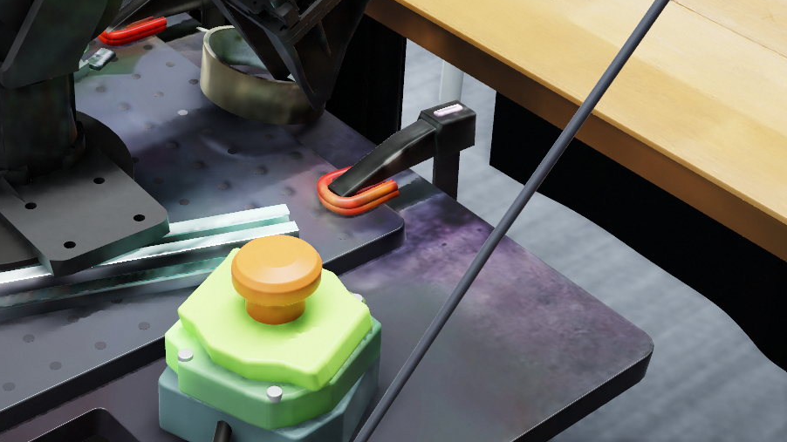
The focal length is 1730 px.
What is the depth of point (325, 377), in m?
0.78
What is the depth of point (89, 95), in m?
1.04
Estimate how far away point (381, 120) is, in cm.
211.8
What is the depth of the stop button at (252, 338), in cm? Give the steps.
Actual size ≈ 10.1 cm
Endpoints: (165, 338), (381, 338)
Size in the image = 381 − 165 = 216 px
Depth = focal length × actual size / size in the image = 1730 × 10.1 / 216 = 80.9 cm
